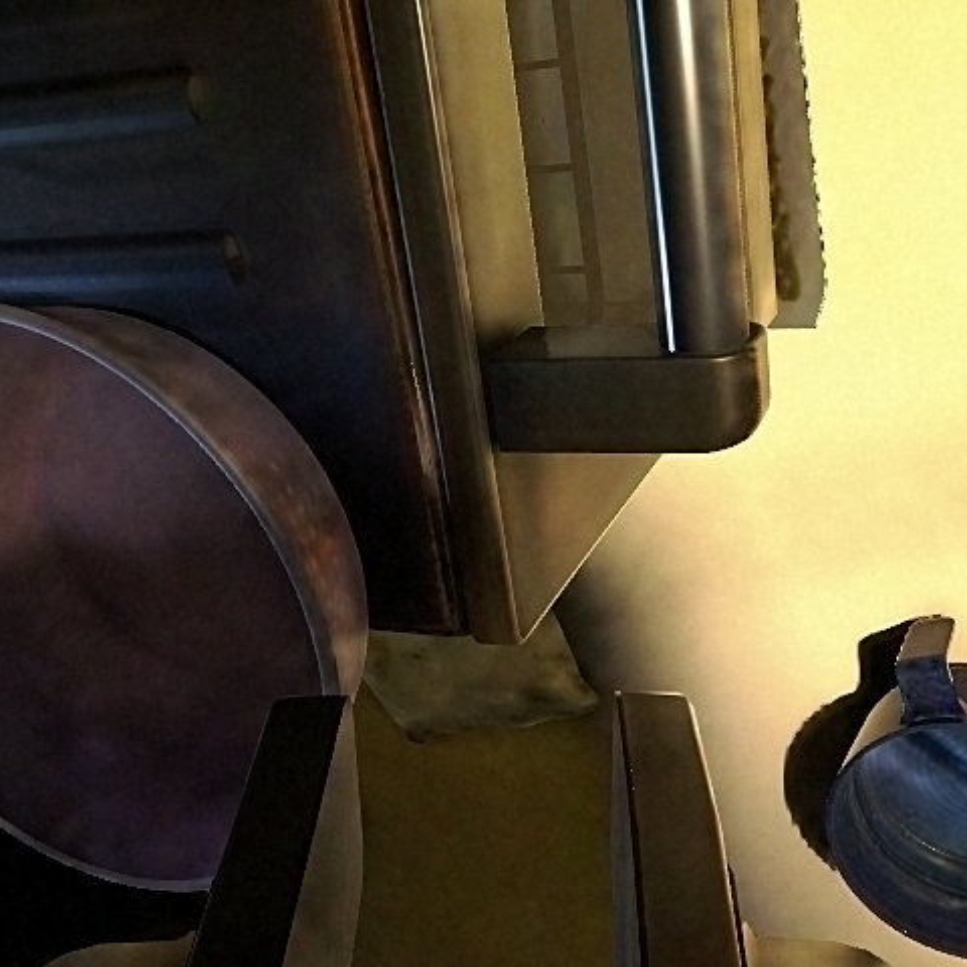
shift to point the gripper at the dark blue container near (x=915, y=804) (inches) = right by 6.1, then down by 10.7
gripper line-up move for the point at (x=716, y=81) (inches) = right by 1.2, then up by 1.8
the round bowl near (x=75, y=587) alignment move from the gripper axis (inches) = left by 3.8, then down by 2.5
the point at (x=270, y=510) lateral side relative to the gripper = left
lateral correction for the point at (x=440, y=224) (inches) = left by 0.5
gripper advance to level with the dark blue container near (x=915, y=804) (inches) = 12.4
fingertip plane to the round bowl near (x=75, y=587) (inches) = 5.6
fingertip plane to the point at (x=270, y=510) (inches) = 3.2
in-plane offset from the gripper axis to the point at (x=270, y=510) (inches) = left by 1.5, then down by 0.5
